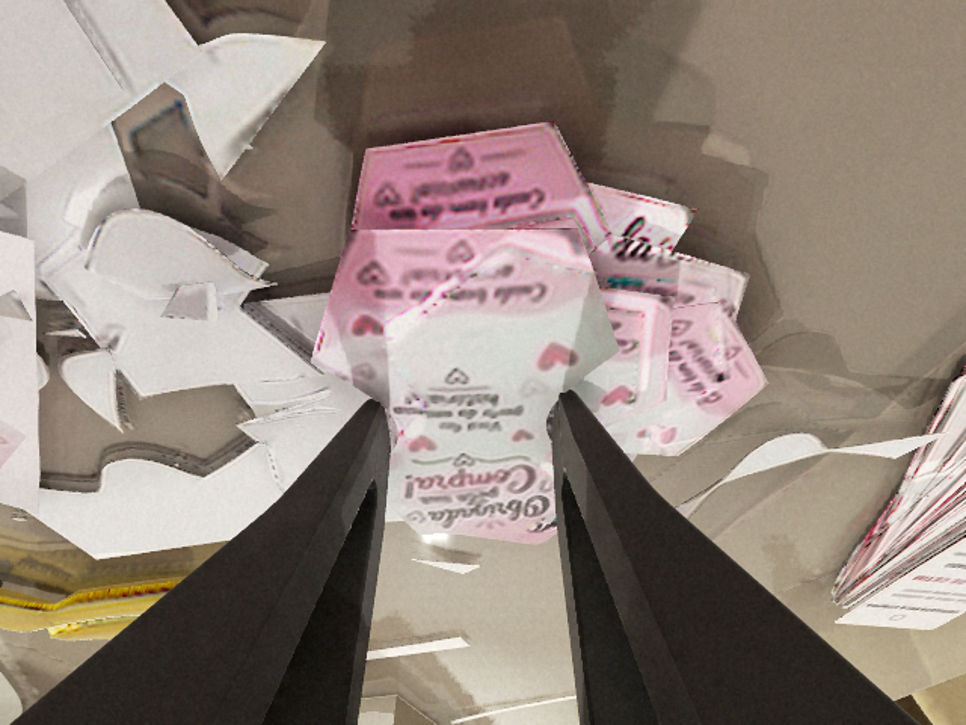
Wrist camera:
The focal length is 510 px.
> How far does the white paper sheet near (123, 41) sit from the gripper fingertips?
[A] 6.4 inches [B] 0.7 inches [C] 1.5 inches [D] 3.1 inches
D
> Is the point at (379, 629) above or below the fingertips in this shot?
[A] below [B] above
A
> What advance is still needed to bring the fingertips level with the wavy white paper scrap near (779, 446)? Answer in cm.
0.6 centimetres
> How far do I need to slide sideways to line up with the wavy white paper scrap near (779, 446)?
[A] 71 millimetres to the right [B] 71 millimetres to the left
A
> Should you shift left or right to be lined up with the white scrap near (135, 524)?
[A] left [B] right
A
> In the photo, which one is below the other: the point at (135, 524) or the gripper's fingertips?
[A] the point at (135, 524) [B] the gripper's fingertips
A
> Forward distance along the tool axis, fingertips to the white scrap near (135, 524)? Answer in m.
0.013 metres
